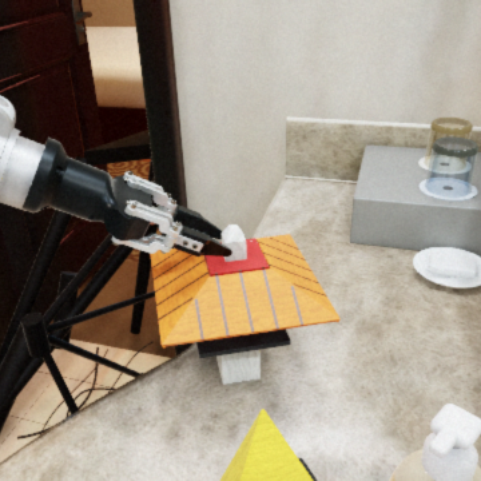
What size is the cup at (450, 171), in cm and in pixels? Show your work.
Actual span ≈ 9.6 cm
Edge pixels: (446, 196), (457, 137)
Apparent span = √((457 - 446)² + (196 - 137)²) = 60 px
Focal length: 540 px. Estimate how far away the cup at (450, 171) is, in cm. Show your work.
Distance = focal length · actual span / apparent span = 540 · 9.6 / 60 = 86.4 cm
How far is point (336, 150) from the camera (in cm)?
109.7
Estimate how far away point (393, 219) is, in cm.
86.7
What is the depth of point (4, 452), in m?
1.549
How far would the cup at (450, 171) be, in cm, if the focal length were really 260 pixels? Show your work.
Distance = focal length · actual span / apparent span = 260 · 9.6 / 60 = 41.6 cm
